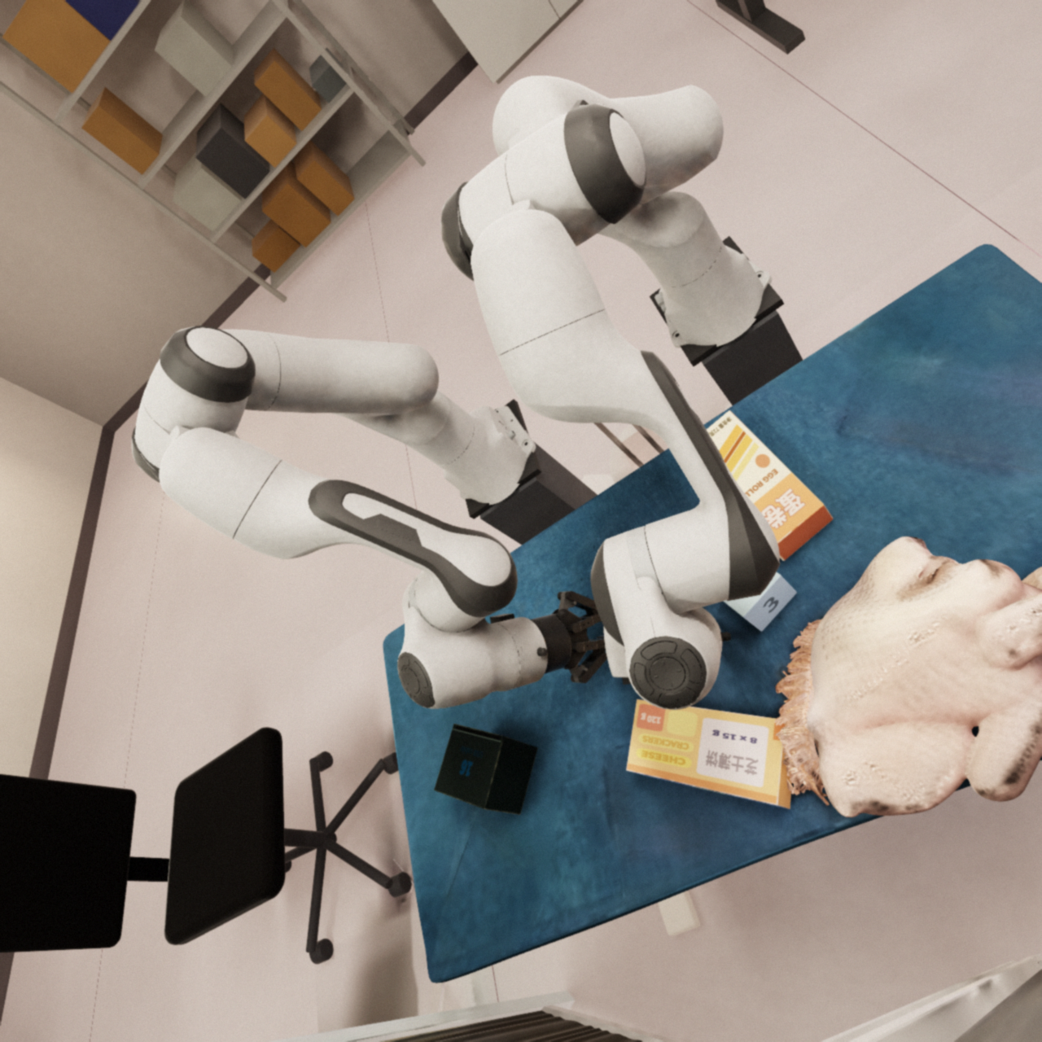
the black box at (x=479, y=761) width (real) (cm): 13
